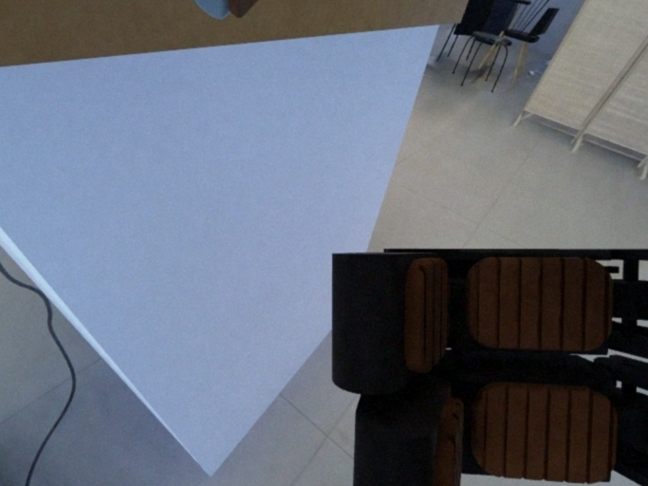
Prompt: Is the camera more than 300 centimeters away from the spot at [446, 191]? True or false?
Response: False.

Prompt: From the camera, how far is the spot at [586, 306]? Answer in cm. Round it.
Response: 5 centimeters.

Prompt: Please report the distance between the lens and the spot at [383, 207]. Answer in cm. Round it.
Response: 148 centimeters.

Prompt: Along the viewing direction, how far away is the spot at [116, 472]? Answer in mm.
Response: 652 millimeters.

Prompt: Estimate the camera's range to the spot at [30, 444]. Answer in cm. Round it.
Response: 67 centimeters.

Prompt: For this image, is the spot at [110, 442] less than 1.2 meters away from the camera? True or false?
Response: True.

